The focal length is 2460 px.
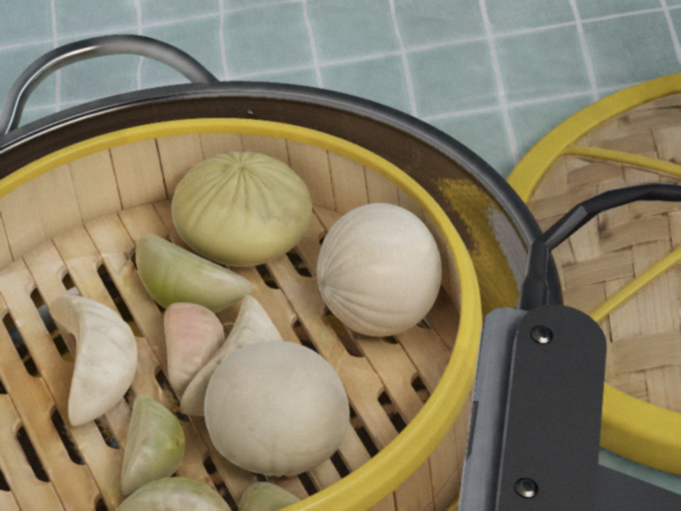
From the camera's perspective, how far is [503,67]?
109.2 centimetres

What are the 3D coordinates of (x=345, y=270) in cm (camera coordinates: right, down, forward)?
(0.2, 0.5, 89.4)

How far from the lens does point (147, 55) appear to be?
1003mm

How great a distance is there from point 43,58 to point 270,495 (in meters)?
0.242

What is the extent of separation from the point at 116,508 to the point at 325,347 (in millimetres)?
104

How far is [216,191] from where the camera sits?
0.935 metres

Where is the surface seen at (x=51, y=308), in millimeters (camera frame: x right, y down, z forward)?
(-109, 20, 929)

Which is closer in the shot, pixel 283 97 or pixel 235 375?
pixel 235 375

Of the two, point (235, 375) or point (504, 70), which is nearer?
point (235, 375)

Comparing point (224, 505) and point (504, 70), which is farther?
point (504, 70)

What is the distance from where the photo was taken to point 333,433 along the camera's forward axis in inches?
33.72

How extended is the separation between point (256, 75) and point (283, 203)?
0.182m

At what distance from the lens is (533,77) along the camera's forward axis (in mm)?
1085

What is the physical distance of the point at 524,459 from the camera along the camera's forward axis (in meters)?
0.530

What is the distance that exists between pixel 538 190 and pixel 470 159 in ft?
0.231

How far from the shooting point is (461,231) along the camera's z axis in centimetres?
96.0

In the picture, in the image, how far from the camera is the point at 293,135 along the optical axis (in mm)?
951
